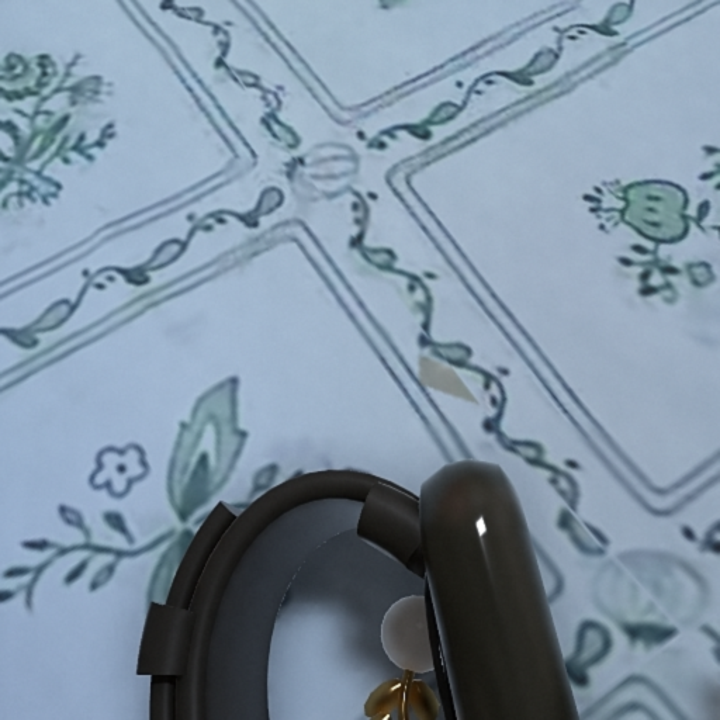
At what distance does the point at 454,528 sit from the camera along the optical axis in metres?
0.075

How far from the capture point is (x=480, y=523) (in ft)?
0.243

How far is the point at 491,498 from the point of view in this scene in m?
0.076

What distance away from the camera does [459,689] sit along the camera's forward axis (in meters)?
0.071

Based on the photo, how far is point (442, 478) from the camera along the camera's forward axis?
7.9 cm

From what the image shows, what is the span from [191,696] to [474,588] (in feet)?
0.109

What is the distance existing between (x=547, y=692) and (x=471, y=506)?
0.058ft

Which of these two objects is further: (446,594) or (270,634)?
(270,634)

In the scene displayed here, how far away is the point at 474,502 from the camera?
75 mm

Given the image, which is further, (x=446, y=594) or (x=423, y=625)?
(x=423, y=625)

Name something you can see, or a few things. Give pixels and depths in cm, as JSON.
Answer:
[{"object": "black smartwatch", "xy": [467, 601], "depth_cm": 7.2}]

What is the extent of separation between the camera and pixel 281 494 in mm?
87

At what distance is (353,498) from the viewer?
8.6 cm

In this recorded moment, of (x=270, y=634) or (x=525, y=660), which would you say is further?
(x=270, y=634)

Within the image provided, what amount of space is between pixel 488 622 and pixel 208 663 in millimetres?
33

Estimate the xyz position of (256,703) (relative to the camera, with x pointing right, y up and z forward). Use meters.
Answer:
(-0.013, -0.043, 0.096)

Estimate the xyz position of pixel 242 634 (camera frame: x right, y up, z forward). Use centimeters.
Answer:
(-1.4, -3.3, 9.3)
